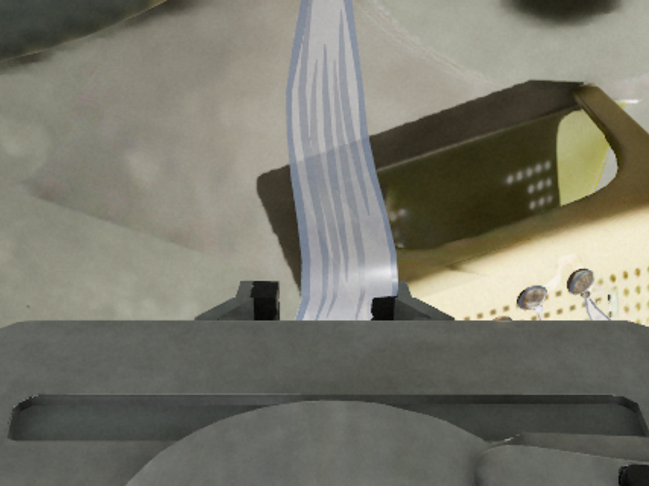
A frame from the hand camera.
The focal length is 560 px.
Question: Which is the more faraway one, the spot at (122,442) or the whitish striped strip located at (353,227)? Use a full sentence.
Answer: Of the spot at (122,442) and the whitish striped strip located at (353,227), the camera is farther from the whitish striped strip located at (353,227).

Question: What's the range from the camera to the spot at (406,400)? Use a full sentence.
Answer: Along the camera's viewing axis, the spot at (406,400) is 13.4 cm out.

Question: i need the depth for the spot at (418,421)
Use a full sentence.
Answer: Along the camera's viewing axis, the spot at (418,421) is 8.9 cm out.

Question: Check which of the spot at (473,430) and the spot at (403,261) is farther from the camera. Use a full sentence.
Answer: Given the spot at (473,430) and the spot at (403,261), the farther one from the lens is the spot at (403,261).

Question: camera to the spot at (640,310) distance pls
Use a full sentence.
Answer: Looking through the camera, the spot at (640,310) is about 47.7 cm away.

Question: how far between the spot at (418,421) and the whitish striped strip located at (353,227)
Use a full sentence.
Answer: Going straight from the spot at (418,421) to the whitish striped strip located at (353,227) covers 10.9 cm.

